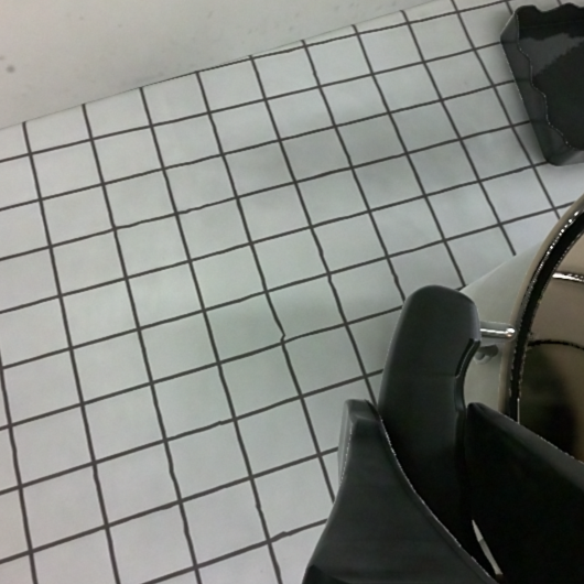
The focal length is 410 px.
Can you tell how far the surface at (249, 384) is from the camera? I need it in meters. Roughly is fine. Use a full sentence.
The distance between the lens and the surface at (249, 384) is 0.28 m.
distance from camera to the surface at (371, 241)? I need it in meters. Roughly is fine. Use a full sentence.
From the viewpoint of this photo, the surface at (371, 241) is 0.32 m away.
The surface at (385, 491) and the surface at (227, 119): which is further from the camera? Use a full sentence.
In this photo, of the surface at (385, 491) and the surface at (227, 119), the more distant one is the surface at (227, 119).
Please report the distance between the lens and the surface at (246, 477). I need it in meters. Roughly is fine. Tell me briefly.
The surface at (246, 477) is at a depth of 0.26 m.
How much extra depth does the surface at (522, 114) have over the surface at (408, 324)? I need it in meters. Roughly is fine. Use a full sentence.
Along the optical axis, the surface at (522, 114) is offset behind the surface at (408, 324) by 0.25 m.
